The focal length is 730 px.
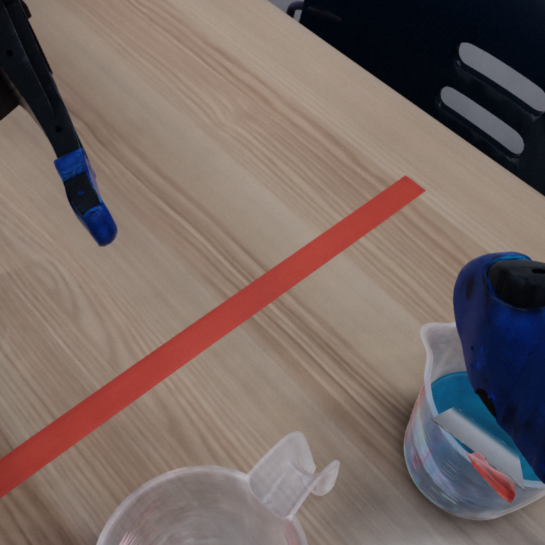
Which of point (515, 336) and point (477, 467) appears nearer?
point (515, 336)

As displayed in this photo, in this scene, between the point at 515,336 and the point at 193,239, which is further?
the point at 193,239

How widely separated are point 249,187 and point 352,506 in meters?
0.244

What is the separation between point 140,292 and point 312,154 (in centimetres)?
17.7

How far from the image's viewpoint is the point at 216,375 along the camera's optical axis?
455mm

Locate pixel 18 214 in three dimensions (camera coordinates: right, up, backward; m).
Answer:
(-0.184, 0.042, -0.522)

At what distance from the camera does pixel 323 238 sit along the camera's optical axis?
519mm

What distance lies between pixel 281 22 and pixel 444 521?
448mm

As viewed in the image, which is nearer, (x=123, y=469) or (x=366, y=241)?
(x=123, y=469)

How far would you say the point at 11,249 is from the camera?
0.504m

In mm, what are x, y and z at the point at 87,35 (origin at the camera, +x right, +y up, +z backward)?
(-163, 209, -639)

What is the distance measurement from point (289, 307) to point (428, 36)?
1.340 ft

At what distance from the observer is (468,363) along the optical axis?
0.117 m

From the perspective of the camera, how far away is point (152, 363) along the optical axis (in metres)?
0.458

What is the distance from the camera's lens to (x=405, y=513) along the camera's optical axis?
1.345 feet

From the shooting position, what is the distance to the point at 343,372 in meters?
0.459

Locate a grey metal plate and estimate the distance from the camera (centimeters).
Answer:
[507, 463], 33.2 centimeters

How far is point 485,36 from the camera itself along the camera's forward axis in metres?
0.717
